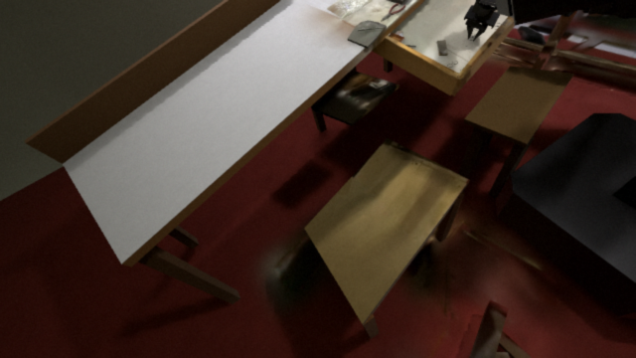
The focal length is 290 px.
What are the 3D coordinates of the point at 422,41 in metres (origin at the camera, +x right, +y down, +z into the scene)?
(0.405, -0.531, 1.117)

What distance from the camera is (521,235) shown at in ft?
3.96

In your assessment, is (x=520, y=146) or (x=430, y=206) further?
(x=520, y=146)

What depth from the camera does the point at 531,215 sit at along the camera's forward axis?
1093 mm

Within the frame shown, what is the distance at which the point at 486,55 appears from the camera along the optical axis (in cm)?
103.0

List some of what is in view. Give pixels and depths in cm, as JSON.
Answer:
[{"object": "wooden stool", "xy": [356, 225], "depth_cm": 97.9}, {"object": "dark grey slab", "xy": [364, 36], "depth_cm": 101.3}]

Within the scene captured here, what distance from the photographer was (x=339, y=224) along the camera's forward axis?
995 millimetres

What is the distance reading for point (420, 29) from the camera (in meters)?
1.14

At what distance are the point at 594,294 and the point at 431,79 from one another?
97.1cm

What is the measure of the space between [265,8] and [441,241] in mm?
1260

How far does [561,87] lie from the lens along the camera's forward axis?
1.11 meters

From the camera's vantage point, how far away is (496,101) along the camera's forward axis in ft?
3.74

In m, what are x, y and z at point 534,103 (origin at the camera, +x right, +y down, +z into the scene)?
(0.820, -0.285, 1.098)

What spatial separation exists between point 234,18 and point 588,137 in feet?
4.90

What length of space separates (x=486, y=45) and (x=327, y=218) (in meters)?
0.81

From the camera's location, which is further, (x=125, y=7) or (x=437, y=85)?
(x=125, y=7)

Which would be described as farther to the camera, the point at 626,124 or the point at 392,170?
the point at 626,124

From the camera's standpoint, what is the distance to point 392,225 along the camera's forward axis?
95.2 centimetres
